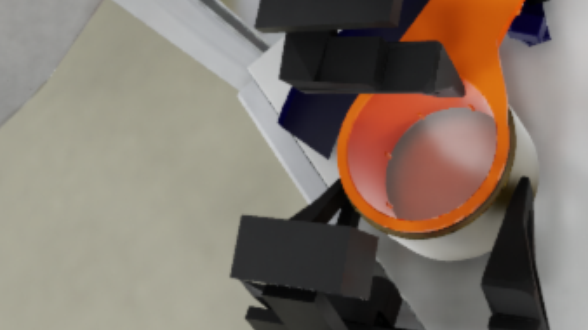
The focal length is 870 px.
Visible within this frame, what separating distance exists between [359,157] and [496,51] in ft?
0.271

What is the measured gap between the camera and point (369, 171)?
425 mm

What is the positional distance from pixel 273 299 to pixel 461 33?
0.166m

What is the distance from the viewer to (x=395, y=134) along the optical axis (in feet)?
1.449

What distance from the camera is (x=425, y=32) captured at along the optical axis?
1.315ft

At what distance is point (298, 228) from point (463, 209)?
0.344ft

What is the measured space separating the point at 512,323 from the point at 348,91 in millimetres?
113

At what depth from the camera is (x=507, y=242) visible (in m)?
0.346

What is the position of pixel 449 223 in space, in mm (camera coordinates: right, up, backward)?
(67, -25, -369)

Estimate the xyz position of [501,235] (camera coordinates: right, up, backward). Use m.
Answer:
(0.086, -0.029, -0.351)

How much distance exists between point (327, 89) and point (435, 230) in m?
0.079

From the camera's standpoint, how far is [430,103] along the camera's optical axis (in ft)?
1.417

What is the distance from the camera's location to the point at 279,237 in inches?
11.54

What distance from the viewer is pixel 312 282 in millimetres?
284

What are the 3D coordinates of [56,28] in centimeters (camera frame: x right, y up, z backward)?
(-7.2, 4.2, -27.3)

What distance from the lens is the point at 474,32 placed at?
15.34 inches

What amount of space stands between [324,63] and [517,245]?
10.7 cm

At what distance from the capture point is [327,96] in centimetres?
44.7
